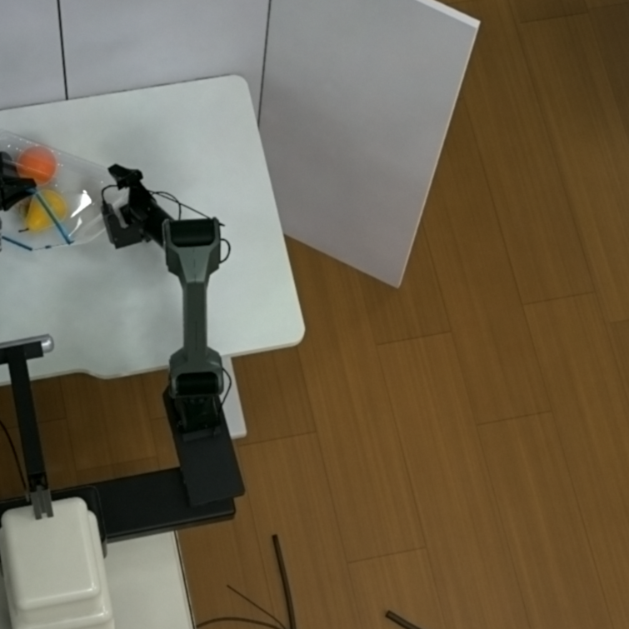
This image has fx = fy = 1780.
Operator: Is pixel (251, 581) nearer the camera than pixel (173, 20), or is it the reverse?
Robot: Pixel (173, 20) is nearer the lens.
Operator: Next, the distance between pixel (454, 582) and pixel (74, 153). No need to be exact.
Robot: Best guess: 1.3 m.
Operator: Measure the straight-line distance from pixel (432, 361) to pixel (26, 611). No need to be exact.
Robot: 1.6 m
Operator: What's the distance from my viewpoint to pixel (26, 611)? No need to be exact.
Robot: 2.9 m or so.
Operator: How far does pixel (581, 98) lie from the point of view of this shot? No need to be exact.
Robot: The depth is 4.6 m.
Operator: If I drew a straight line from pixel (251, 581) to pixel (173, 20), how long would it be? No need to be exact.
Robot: It's about 1.3 m.
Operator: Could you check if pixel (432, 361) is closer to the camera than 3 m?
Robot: No.
